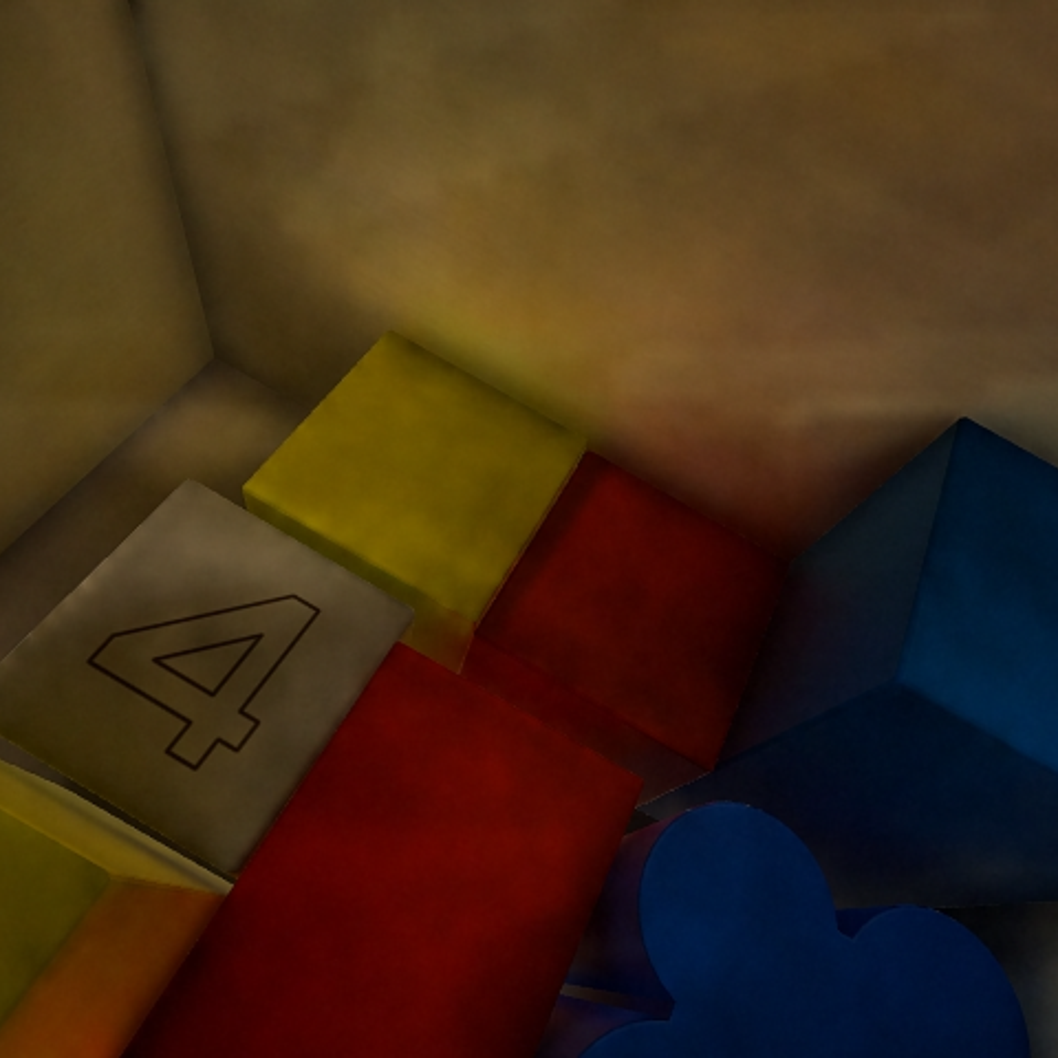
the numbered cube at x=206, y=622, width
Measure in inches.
1.1 in

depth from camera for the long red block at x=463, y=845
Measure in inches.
2.7 in

